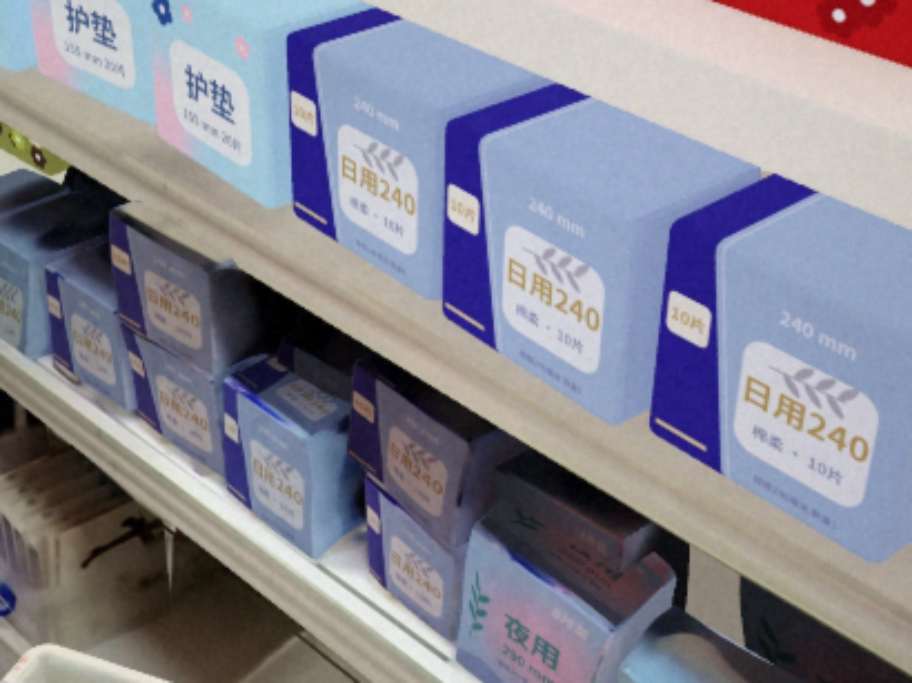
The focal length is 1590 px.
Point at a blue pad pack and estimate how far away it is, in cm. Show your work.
Position in the image: (301, 446)
Edge pixels: (268, 358), (315, 560)
Size in the image = sqrt((315 - 268)**2 + (560 - 358)**2) = 207 px
Physical size ~ 17.0 cm
Distance from the camera = focal length * physical size / size in the image = 1590 * 17.0 / 207 = 130.6 cm
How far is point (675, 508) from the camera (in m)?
0.957
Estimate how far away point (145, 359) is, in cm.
136.0
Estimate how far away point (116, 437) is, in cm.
141.7
